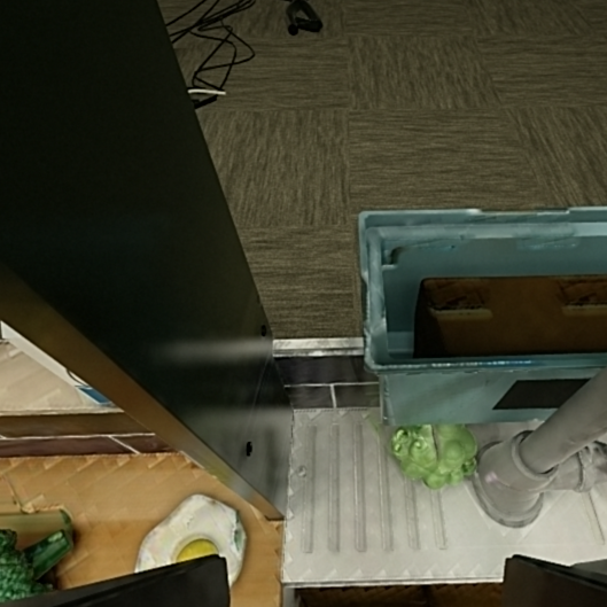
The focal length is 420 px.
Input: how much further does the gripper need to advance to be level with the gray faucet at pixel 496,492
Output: 180 mm.
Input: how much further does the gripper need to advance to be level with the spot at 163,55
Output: 66 mm.
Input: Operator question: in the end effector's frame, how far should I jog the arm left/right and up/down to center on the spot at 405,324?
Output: 32 mm right / 33 mm down.
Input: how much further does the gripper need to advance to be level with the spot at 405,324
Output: 228 mm.
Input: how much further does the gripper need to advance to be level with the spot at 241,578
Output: 157 mm.
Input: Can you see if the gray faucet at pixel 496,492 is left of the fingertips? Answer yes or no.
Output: No
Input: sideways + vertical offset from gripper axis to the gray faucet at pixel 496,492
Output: 91 mm right / 138 mm down.
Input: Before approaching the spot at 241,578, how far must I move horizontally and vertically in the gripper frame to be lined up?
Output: 80 mm left / 185 mm down.
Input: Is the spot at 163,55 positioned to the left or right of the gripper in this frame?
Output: Left!
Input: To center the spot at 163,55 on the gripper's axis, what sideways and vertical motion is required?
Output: 56 mm left / 104 mm up.
